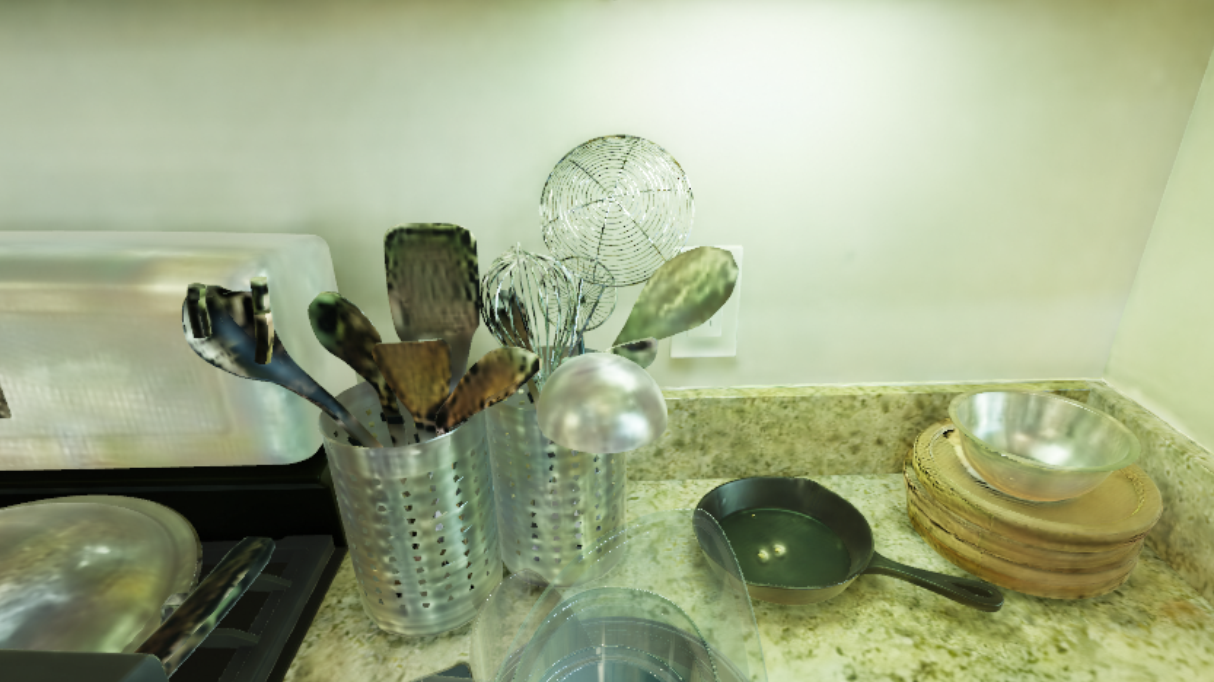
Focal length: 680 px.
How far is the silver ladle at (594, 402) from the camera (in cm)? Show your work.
Actual size ≈ 8.2 cm
Endpoints: (538, 407), (664, 398)
Size in pixels = √((664 − 538)² + (407 − 398)²) = 126 px
Depth = focal length × actual size ÷ size in pixels = 680 × 8.2 ÷ 126 = 44.3 cm
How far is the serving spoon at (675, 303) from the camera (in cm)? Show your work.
Actual size ≈ 5.2 cm
Endpoints: (650, 277), (698, 326)
Size in pixels = √((698 − 650)² + (326 − 277)²) = 69 px
Depth = focal length × actual size ÷ size in pixels = 680 × 5.2 ÷ 69 = 51.2 cm
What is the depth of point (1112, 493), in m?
0.574
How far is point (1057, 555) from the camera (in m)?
0.535
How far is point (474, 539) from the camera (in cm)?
52.6
